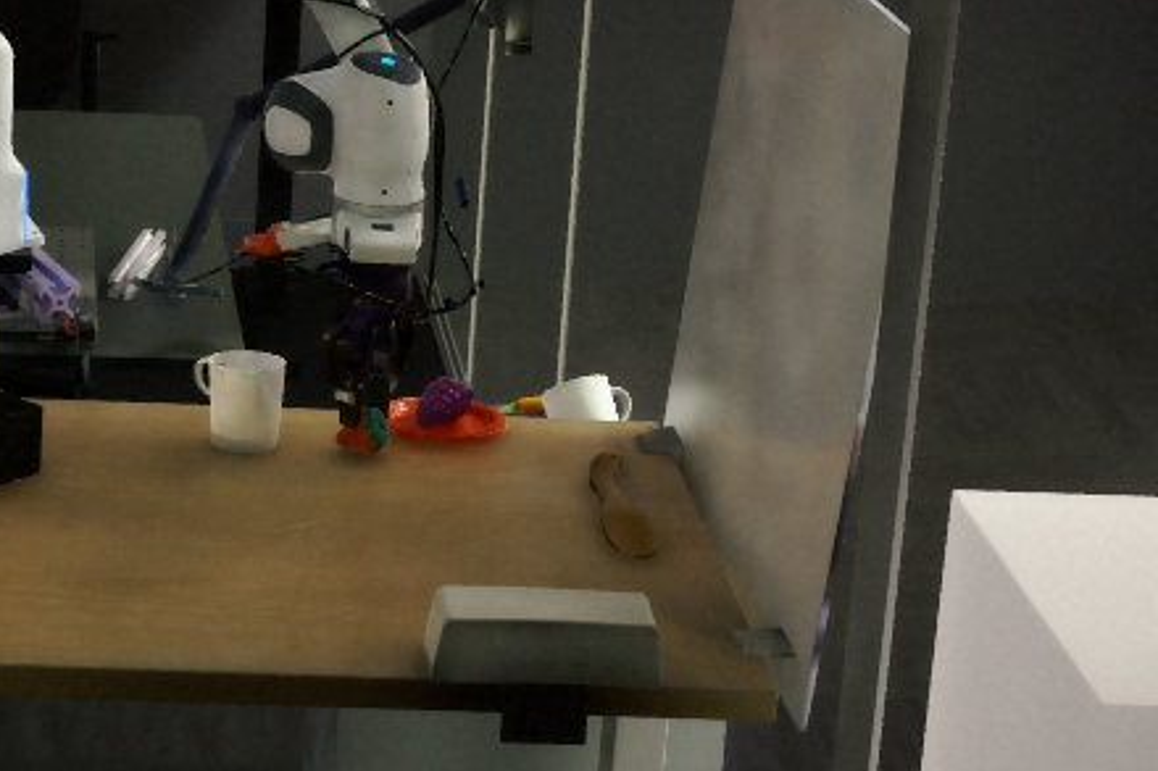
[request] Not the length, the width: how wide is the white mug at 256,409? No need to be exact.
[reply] Approx. 7 cm.
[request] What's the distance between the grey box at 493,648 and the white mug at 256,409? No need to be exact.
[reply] Approx. 62 cm.
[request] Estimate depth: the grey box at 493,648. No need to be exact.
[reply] Approx. 292 cm.
